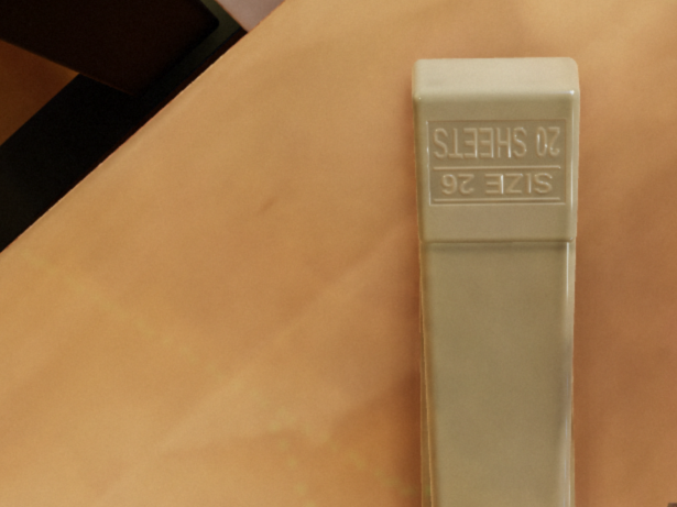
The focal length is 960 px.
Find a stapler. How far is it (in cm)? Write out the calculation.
Position in the image: (509, 418)
Endpoints: (420, 370), (572, 370)
Span in pixels = 572 - 420 = 152 px
True span: about 3.0 cm
Distance from the camera = focal length * true span / span in pixels = 960 * 3.0 / 152 = 18.9 cm
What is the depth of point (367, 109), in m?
0.24
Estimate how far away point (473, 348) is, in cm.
18.6
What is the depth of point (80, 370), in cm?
23.6
